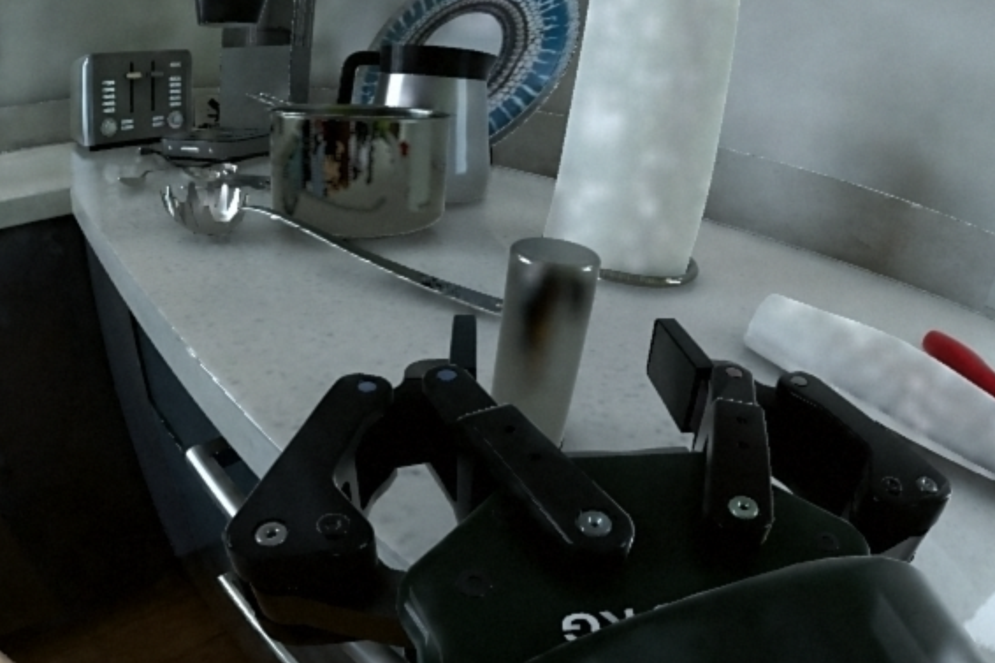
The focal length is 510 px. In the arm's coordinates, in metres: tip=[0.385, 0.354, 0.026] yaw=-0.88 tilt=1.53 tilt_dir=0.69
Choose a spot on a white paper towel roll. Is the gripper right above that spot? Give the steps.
White paper towel roll: at (663, 171)
Spot straight below the gripper: (538, 452)
Offset right in the image ≈ 0.106 m
Offset up in the image ≈ 0.202 m
Image right, in the arm's axes = (cos(yaw), sin(yaw)) = (cos(-0.88), sin(-0.88)) = (0.637, -0.771)
Image up, in the arm's axes = (-sin(yaw), cos(yaw)) = (0.771, 0.637)
Move = offset right · image right + offset up · image up = 0.106 · (0.637, -0.771) + 0.202 · (0.771, 0.637) = (0.223, 0.047) m
Goal = tip + move = (0.385, 0.354) + (0.223, 0.047) = (0.608, 0.401) m
Distance to move = √(0.223² + 0.047²) = 0.228 m
Lined up (within 0.02 m)? 0.228 ≥ 0.02, so no
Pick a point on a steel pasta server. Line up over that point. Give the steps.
Steel pasta server: at (217, 218)
Spot straight below the gripper: (538, 452)
Offset right in the image ≈ -0.253 m
Offset up in the image ≈ 0.252 m
Image right, in the arm's axes = (cos(yaw), sin(yaw)) = (cos(-0.88), sin(-0.88)) = (0.637, -0.771)
Image up, in the arm's axes = (-sin(yaw), cos(yaw)) = (0.771, 0.637)
Move = offset right · image right + offset up · image up = -0.253 · (0.637, -0.771) + 0.252 · (0.771, 0.637) = (0.033, 0.356) m
Goal = tip + move = (0.385, 0.354) + (0.033, 0.356) = (0.418, 0.710) m
Distance to move = √(0.033² + 0.356²) = 0.358 m
Lined up to begin with (within 0.02 m)? 0.358 ≥ 0.02, so no
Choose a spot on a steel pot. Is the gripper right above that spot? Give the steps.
Steel pot: at (366, 190)
Spot straight below the gripper: (538, 452)
Offset right in the image ≈ -0.111 m
Offset up in the image ≈ 0.228 m
Image right, in the arm's axes = (cos(yaw), sin(yaw)) = (cos(-0.88), sin(-0.88)) = (0.637, -0.771)
Image up, in the arm's axes = (-sin(yaw), cos(yaw)) = (0.771, 0.637)
Move = offset right · image right + offset up · image up = -0.111 · (0.637, -0.771) + 0.228 · (0.771, 0.637) = (0.105, 0.231) m
Goal = tip + move = (0.385, 0.354) + (0.105, 0.231) = (0.490, 0.585) m
Distance to move = √(0.105² + 0.231²) = 0.254 m
Lined up (within 0.02 m)? 0.254 ≥ 0.02, so no
